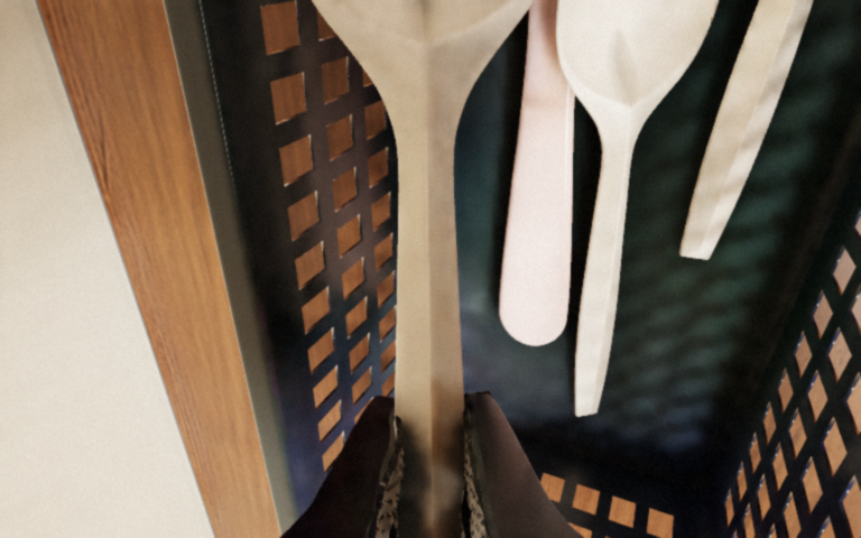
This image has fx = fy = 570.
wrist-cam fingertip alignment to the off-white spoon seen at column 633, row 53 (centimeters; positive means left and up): [-5, 5]
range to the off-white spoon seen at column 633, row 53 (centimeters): 14
